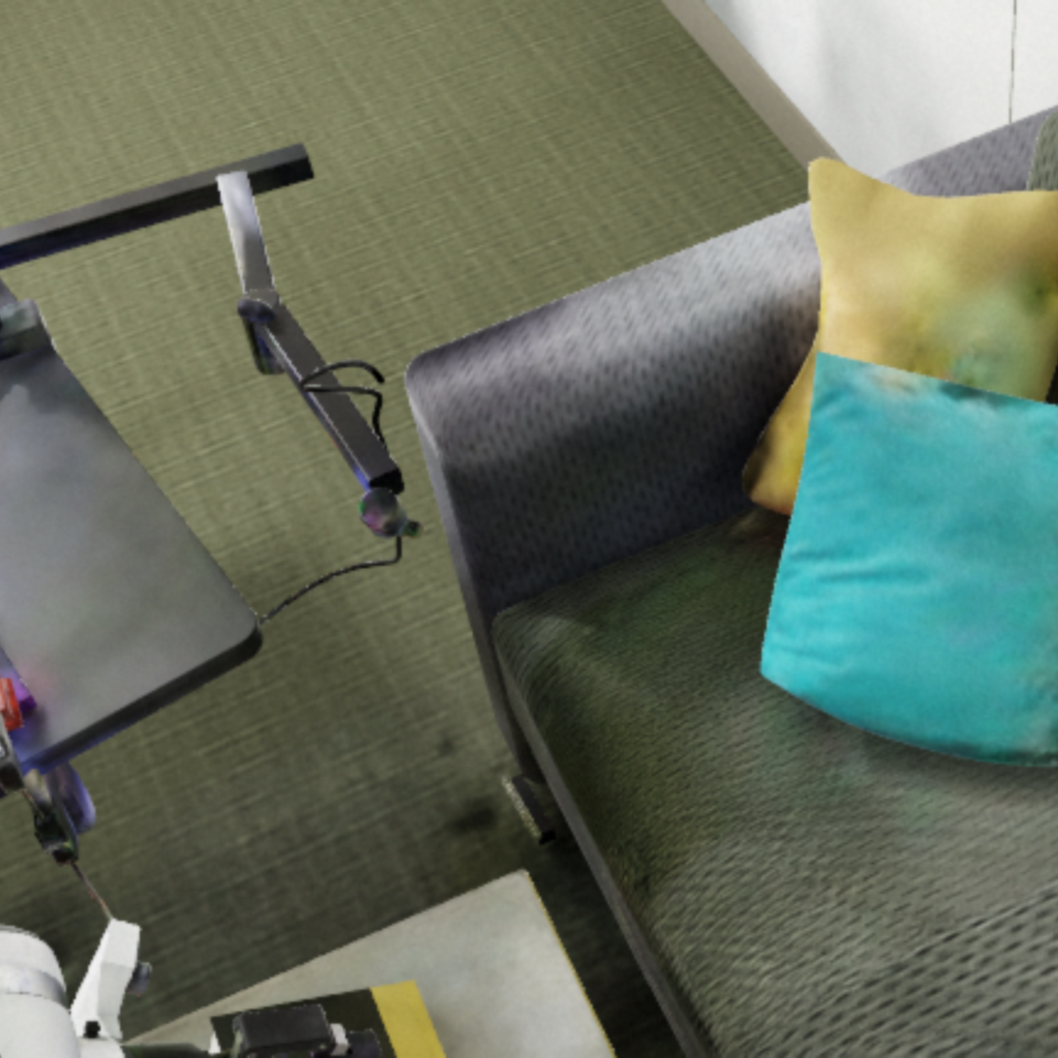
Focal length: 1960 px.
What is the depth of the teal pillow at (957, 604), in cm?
162.5
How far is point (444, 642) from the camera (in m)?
2.359
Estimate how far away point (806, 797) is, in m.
1.654
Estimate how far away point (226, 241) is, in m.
2.900
